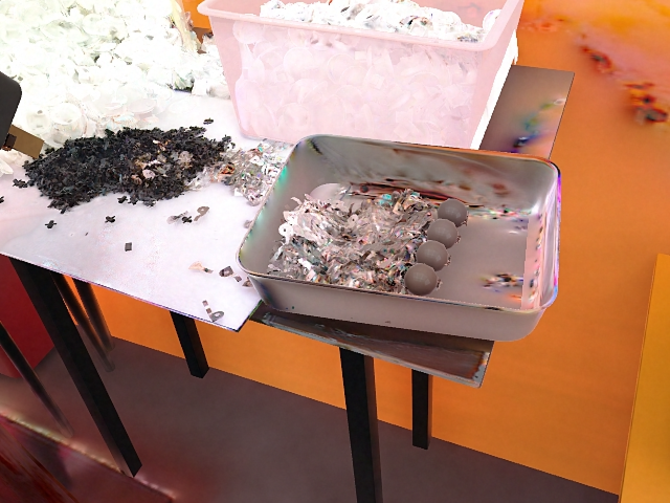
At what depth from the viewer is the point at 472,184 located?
2.113 feet

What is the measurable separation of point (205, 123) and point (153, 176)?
126 mm

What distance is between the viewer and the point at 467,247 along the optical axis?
0.601m

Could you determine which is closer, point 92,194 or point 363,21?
point 92,194

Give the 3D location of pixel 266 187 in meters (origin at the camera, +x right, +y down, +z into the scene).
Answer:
(-0.067, -0.063, 0.679)

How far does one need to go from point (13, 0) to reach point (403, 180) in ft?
2.075

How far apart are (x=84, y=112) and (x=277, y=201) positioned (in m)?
0.310

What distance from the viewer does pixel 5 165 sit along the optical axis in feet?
2.451

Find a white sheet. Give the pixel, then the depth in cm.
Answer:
[84, 237], 64.6 cm

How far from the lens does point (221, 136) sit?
0.766 meters

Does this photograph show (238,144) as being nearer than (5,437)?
Yes

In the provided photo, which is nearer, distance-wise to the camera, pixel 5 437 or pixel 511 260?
pixel 511 260

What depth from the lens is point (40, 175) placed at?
2.343 feet

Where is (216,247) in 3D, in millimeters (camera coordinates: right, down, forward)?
(-107, -3, 619)

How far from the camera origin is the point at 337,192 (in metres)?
0.669

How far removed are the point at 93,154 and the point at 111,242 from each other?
15.5cm

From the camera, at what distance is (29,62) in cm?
83.3

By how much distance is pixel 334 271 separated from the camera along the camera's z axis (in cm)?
55.4
